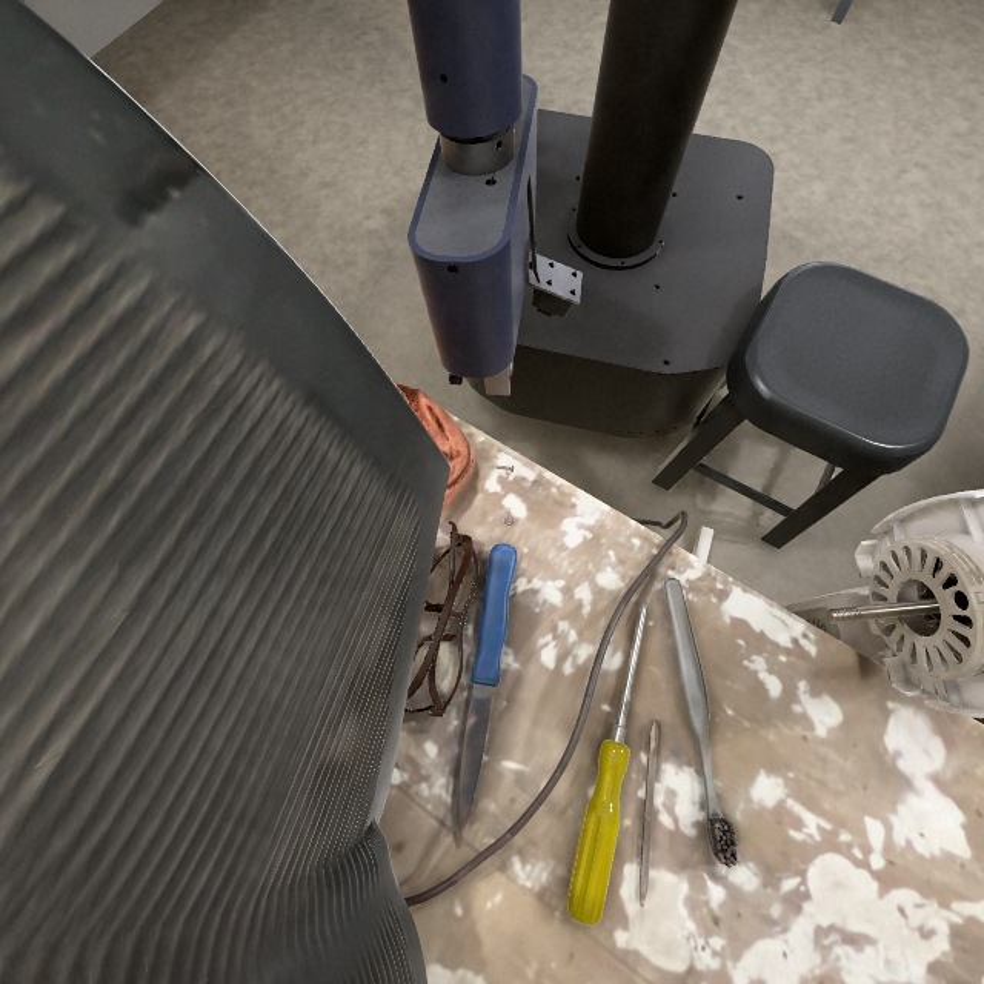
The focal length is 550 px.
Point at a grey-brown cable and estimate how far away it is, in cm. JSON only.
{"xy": [523, 817], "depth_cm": 35.7}
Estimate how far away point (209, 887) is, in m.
0.180
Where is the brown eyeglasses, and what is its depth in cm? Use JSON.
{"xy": [443, 655], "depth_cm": 42.7}
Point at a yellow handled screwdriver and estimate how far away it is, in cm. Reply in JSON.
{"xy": [608, 786], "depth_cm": 38.3}
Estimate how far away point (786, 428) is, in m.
0.887
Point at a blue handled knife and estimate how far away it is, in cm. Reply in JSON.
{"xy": [486, 648], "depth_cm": 42.4}
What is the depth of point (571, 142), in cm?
114.5
